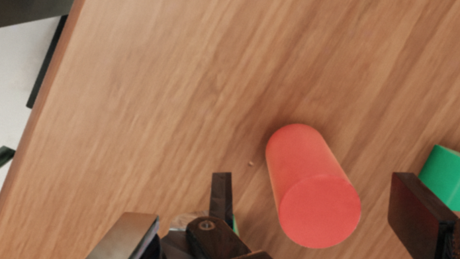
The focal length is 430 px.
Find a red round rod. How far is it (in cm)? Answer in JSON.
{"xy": [305, 194], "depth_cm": 15.4}
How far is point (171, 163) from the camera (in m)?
0.217
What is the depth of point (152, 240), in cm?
11.2
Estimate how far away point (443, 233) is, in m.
0.127
